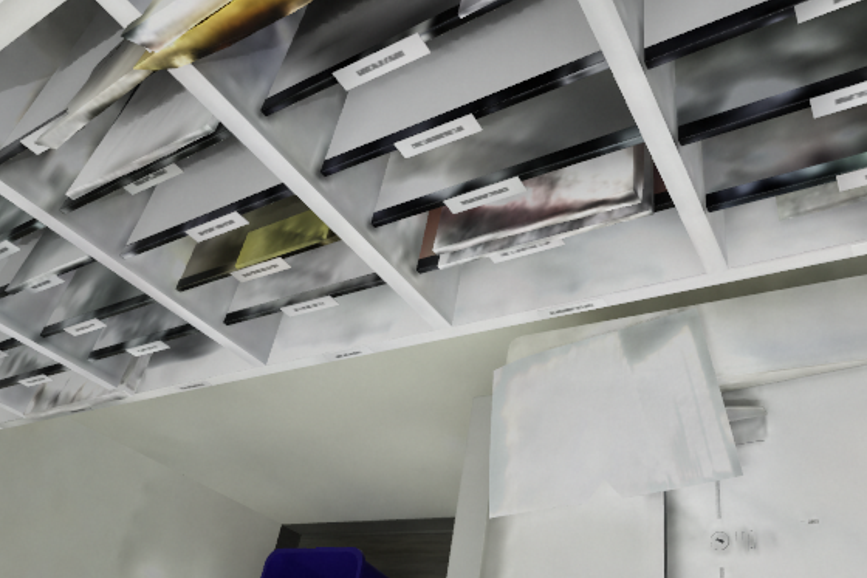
The overall length of the white paper at <627, 426> works out to 274 mm.
The distance from the camera to the white paper at <627, 426> is 773 mm.
